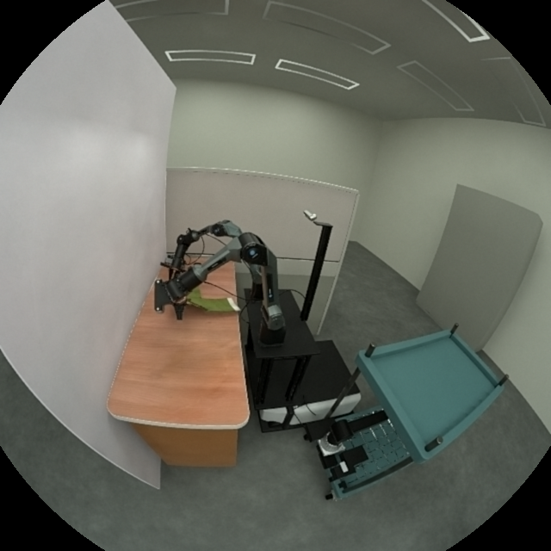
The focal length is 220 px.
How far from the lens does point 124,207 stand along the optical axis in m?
0.644

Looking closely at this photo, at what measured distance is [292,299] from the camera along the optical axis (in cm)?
116.4

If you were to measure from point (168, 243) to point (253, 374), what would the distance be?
38.39 inches

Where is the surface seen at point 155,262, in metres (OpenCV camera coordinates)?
(-0.663, -0.074, 1.109)

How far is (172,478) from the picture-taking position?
0.733 m

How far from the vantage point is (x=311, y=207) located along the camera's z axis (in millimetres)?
1415

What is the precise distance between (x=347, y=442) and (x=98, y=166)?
64.17 inches

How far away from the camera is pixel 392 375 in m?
0.689

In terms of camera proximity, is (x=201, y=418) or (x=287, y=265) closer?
(x=201, y=418)

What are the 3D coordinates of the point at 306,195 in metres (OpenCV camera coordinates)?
(0.203, -0.514, 1.369)

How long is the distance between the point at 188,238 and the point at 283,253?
69.4 cm

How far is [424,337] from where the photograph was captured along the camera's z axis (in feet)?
2.816

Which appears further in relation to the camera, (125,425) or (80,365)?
(125,425)

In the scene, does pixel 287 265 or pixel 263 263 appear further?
pixel 287 265

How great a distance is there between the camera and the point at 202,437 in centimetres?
62.2

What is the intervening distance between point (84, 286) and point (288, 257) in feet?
4.220

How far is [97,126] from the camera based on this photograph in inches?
13.88

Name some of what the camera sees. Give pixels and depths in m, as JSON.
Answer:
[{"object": "cart", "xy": [444, 378], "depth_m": 0.669}, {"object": "green garment", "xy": [211, 304], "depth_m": 0.997}]
